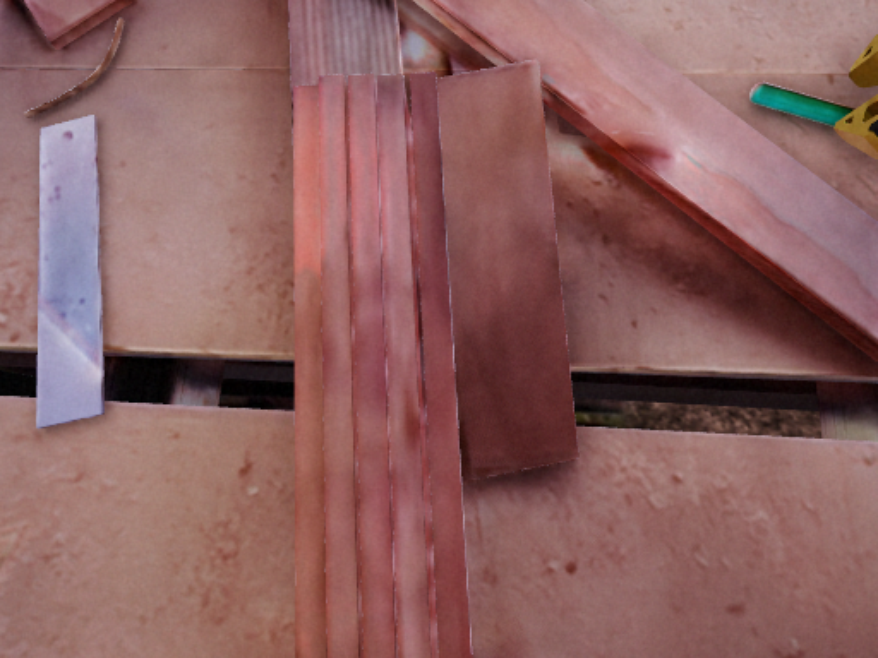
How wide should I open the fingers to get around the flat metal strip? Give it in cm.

About 3.8 cm

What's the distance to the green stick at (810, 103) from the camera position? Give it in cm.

About 30.6 cm

